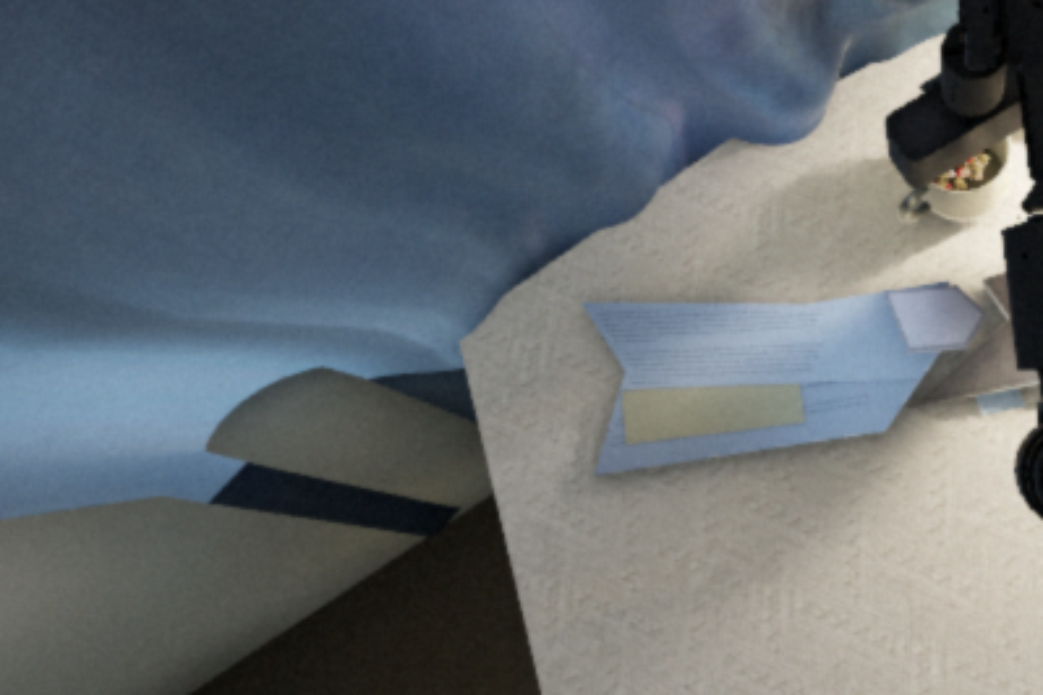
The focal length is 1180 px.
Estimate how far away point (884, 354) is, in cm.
110.8
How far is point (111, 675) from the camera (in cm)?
174.7
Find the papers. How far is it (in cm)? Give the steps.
Position in the image: (822, 364)
Endpoints: (620, 387), (930, 368)
Apparent size = sqrt((930 - 620)^2 + (387 - 368)^2) = 311 px
Physical size: about 29.7 cm
Distance from the camera = focal length * physical size / apparent size = 1180 * 29.7 / 311 = 112.7 cm
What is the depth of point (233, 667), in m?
2.013
